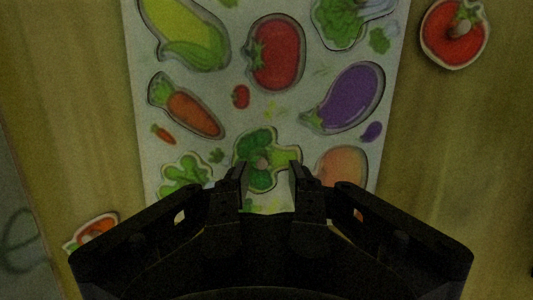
the surface at (110, 53) left-right relation to gripper: left
the surface at (436, 155) left-right relation to gripper: right
the surface at (64, 7) left-right relation to gripper: left
